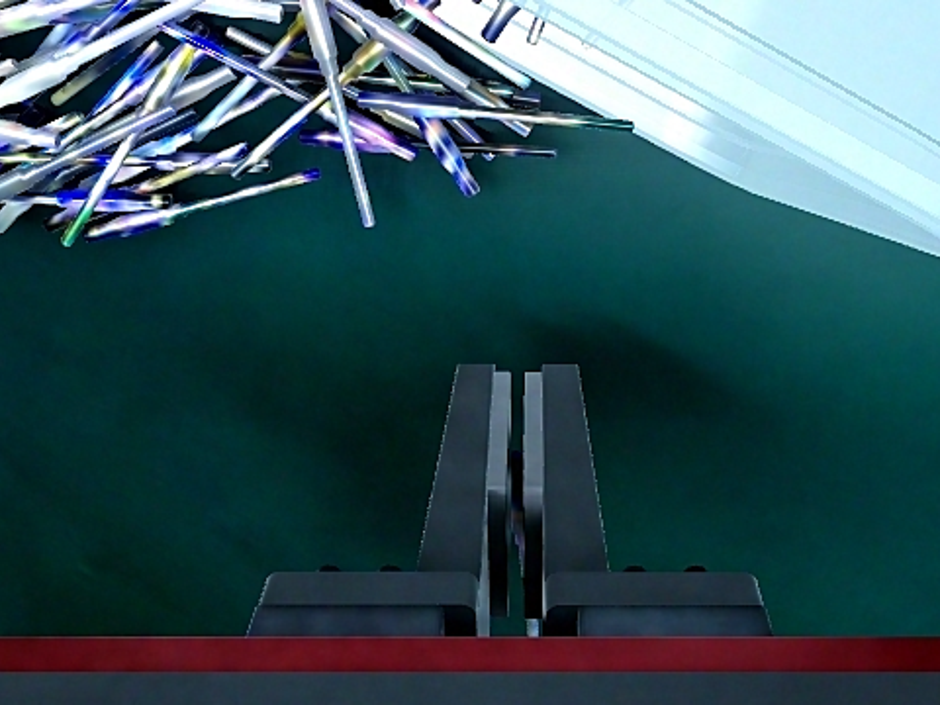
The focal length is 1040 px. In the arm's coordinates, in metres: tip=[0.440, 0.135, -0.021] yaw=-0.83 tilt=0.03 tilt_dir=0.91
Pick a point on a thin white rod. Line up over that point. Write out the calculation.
Thin white rod: pixel (8, 91)
Spot straight below the gripper: (521, 341)
Gap right in the picture ~ -0.092 m
Gap up in the picture ~ 0.060 m
Picture right, in the arm's axes = (cos(yaw), sin(yaw)) = (cos(-0.83), sin(-0.83)) = (0.675, -0.738)
Picture up, in the arm's axes = (-sin(yaw), cos(yaw)) = (0.738, 0.675)
Move = gap right * picture right + gap up * picture up = -0.092 * (0.675, -0.738) + 0.060 * (0.738, 0.675) = (-0.018, 0.108) m
Target = tip + move = (0.440, 0.135) + (-0.018, 0.108) = (0.422, 0.243) m
Distance to move = sqrt((-0.018)**2 + 0.108**2) = 0.109 m
Already lined up (within 0.02 m)? 0.109 >= 0.02, so no
